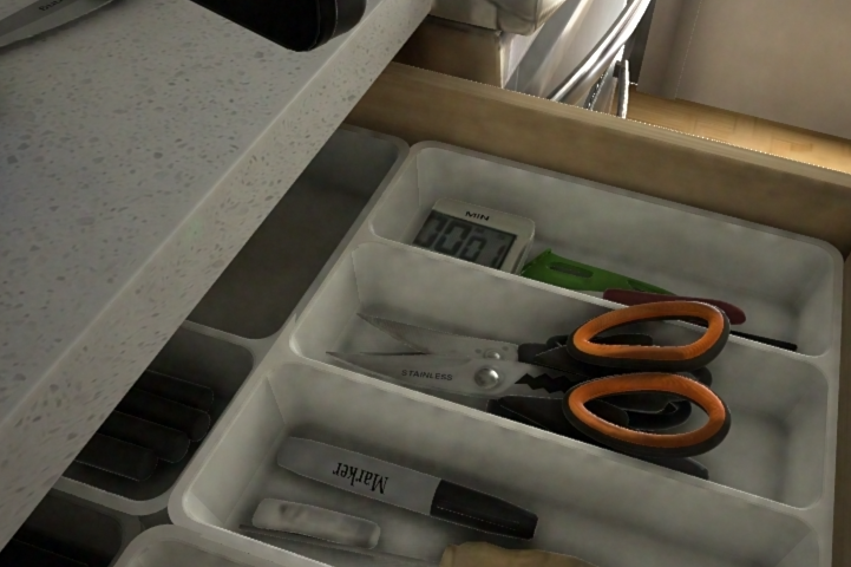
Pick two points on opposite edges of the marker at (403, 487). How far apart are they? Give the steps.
True size: about 13.4 cm
Opposite edges: (279, 448), (536, 529)
Apparent size = sqrt((536 - 279)^2 + (529 - 448)^2) = 269 px
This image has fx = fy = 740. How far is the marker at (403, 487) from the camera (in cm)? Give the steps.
Distance from the camera = focal length * true size / apparent size = 740 * 13.4 / 269 = 36.9 cm
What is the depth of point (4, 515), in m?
0.223
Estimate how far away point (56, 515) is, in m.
0.328
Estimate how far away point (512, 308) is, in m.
0.428
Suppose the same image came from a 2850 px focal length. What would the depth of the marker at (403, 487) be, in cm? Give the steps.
Distance from the camera = focal length * true size / apparent size = 2850 * 13.4 / 269 = 142.0 cm
